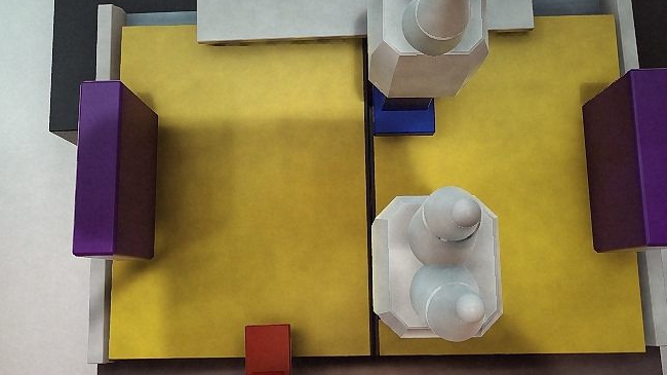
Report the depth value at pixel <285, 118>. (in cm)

15.6 centimeters

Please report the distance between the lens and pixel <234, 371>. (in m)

0.154 meters

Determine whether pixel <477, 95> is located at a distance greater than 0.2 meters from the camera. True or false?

false

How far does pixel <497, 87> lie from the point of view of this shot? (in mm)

157 millimeters

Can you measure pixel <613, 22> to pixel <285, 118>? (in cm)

9.3 centimeters

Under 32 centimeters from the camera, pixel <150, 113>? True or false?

true

